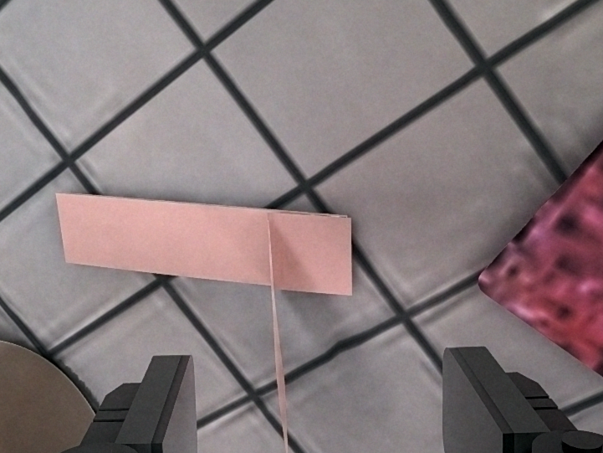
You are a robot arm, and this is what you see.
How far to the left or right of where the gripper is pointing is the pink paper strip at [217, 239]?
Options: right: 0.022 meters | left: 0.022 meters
left: 0.022 meters

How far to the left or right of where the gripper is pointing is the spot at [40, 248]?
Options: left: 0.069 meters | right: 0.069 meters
left: 0.069 meters

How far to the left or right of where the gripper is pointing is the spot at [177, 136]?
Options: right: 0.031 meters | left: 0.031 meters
left: 0.031 meters

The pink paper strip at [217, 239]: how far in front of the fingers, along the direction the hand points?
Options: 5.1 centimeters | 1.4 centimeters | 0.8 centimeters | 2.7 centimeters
5.1 centimeters

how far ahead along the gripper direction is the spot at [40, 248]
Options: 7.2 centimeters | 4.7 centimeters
7.2 centimeters

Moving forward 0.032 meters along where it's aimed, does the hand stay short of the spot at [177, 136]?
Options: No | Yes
Yes

